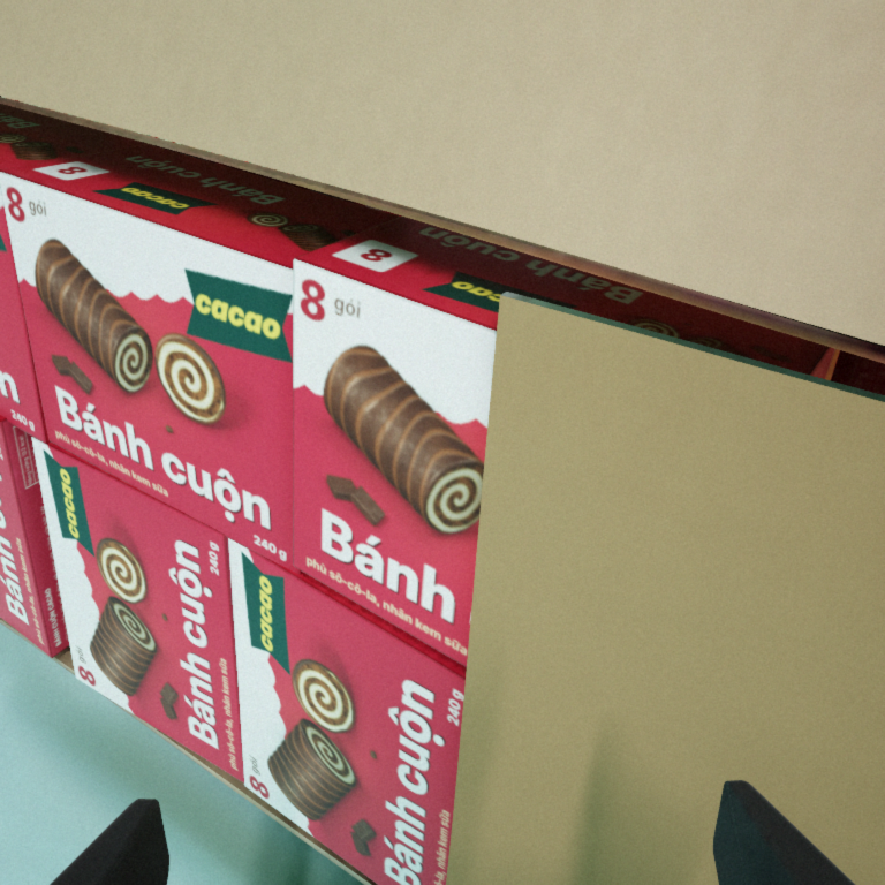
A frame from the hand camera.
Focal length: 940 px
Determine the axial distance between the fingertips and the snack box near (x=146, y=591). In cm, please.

17.9

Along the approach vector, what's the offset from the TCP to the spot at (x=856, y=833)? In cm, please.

4.3

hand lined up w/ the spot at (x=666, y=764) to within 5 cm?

no

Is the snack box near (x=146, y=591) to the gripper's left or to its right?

left

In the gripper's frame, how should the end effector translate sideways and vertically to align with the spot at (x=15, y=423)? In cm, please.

15.6 to the left, 4.3 down

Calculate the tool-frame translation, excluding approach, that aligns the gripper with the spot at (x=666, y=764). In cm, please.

5.3 to the right, 5.9 down

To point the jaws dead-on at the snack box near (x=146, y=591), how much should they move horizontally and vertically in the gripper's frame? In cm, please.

10.6 to the left, 9.3 down

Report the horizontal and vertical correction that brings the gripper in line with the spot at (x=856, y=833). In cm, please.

8.8 to the right, 5.5 down

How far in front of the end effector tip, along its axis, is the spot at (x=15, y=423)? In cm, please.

21.4

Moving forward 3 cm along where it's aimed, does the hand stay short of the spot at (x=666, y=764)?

yes

